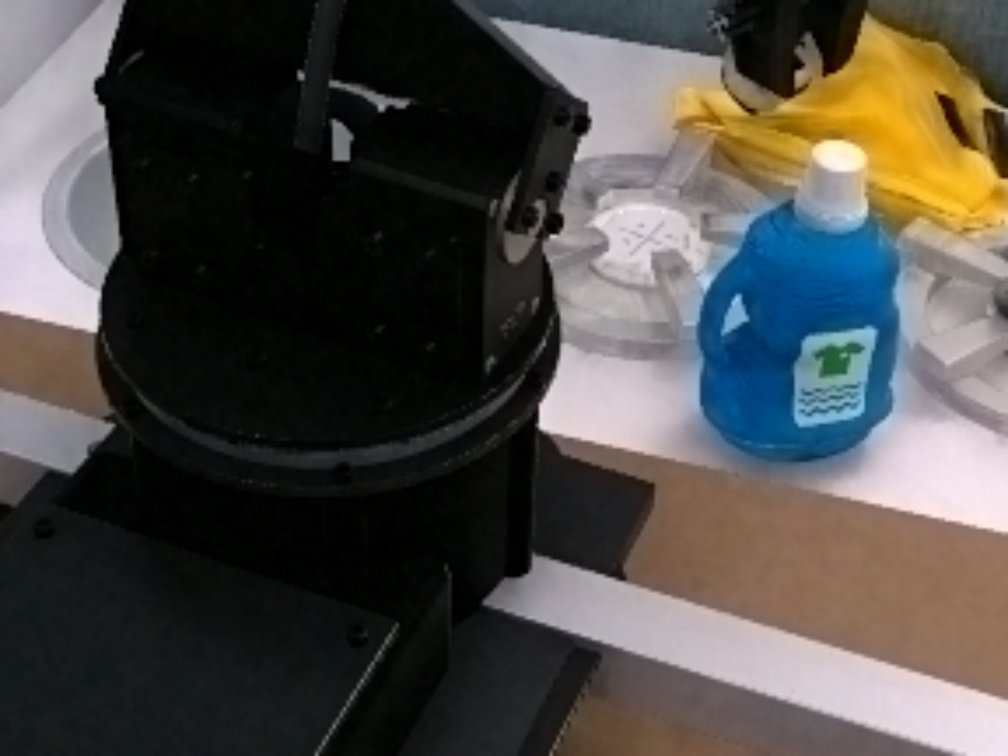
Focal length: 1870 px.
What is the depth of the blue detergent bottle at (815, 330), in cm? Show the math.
Actual size ≈ 7.1 cm
Opposite edges: (696, 330), (898, 330)
Size in pixels = 898 - 696 = 202 px
Distance from the camera = focal length · actual size / size in pixels = 1870 · 7.1 / 202 = 65.7 cm
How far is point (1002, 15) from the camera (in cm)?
86.9
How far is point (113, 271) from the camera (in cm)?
41.7
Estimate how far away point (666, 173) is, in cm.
79.5
